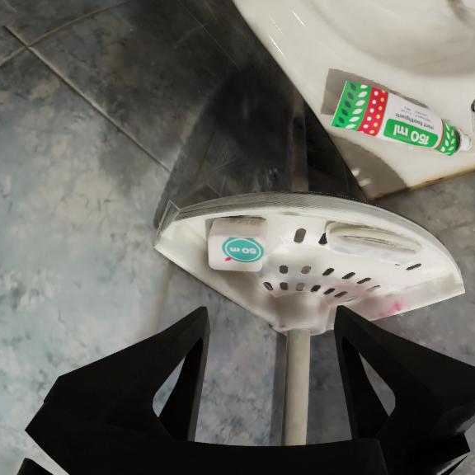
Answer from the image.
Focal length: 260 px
Input: What distance is the white dental floss pack at (x=228, y=245) from the robot's fingertips?
(A) 18 mm (B) 36 mm (C) 72 mm
Output: (C) 72 mm
Input: Give the fingertip-relative position of the spot at pixel (x=433, y=119), gripper frame.
(A) 156 mm to the right, 105 mm up, 134 mm forward (B) 156 mm to the left, 105 mm up, 134 mm forward (C) 156 mm to the right, 105 mm down, 134 mm forward (D) 156 mm to the left, 105 mm down, 134 mm forward
Output: (A) 156 mm to the right, 105 mm up, 134 mm forward
Input: What distance is the white corner caddy tray at (x=439, y=285) from the camera at?
(A) 220 mm (B) 156 mm
Output: (A) 220 mm
Input: How much lateral travel brings the tool tip in line with the white corner caddy tray at (x=439, y=285)?
(A) 168 mm to the left (B) 168 mm to the right
Output: (B) 168 mm to the right
